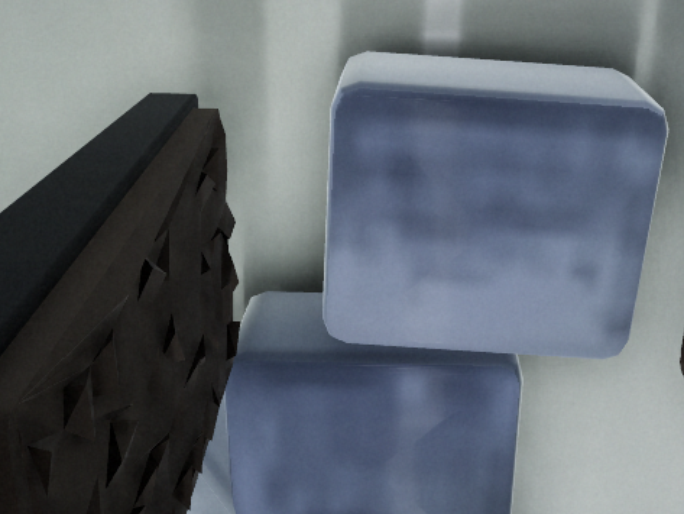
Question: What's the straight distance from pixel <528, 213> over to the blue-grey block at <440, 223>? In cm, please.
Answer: Roughly 0.9 centimeters.

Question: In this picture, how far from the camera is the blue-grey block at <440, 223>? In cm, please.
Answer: Roughly 8.5 centimeters.

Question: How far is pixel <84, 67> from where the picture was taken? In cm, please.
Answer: Roughly 10.0 centimeters.

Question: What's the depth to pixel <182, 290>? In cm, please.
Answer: Roughly 6.1 centimeters.

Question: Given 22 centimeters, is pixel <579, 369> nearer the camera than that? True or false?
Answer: True.

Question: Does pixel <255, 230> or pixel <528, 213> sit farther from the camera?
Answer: Pixel <255, 230>.

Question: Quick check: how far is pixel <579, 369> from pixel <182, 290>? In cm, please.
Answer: Roughly 6.5 centimeters.

